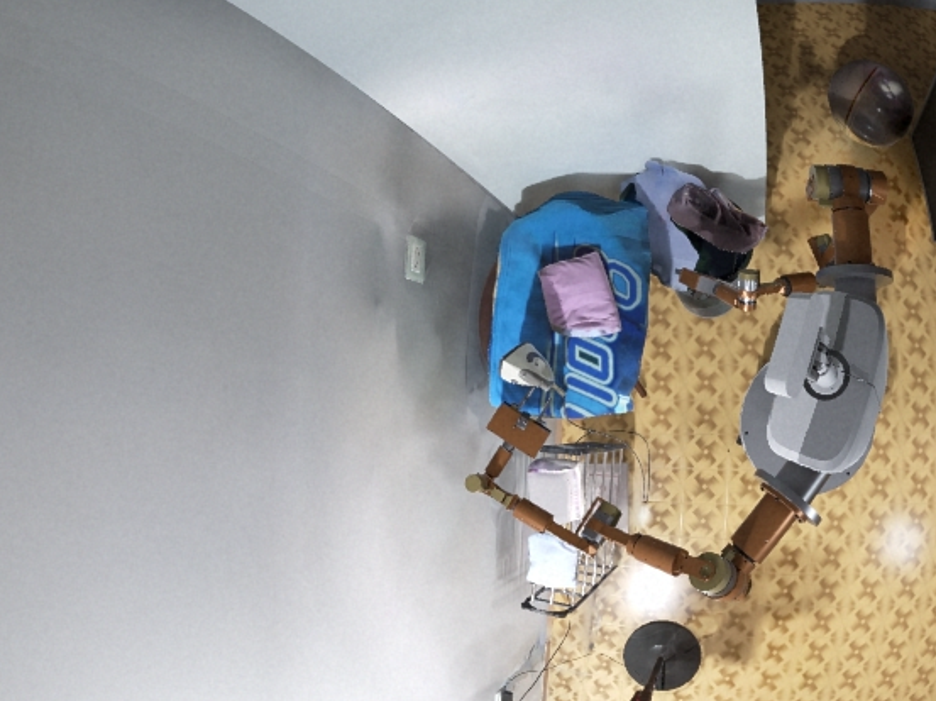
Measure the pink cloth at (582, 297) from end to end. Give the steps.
Real size ≈ 19.1 cm
Edges: (546, 308), (610, 290)
Size in pixels = sqrt((610 - 546)^2 + (308 - 290)^2) = 66 px
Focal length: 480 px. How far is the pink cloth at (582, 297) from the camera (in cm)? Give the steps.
Distance from the camera = focal length * real size / size in pixels = 480 * 19.1 / 66 = 138.9 cm
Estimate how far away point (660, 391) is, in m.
2.093
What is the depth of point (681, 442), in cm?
203.0
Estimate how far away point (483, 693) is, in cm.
163.4
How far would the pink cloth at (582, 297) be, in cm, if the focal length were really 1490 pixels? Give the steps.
Distance from the camera = focal length * real size / size in pixels = 1490 * 19.1 / 66 = 431.2 cm
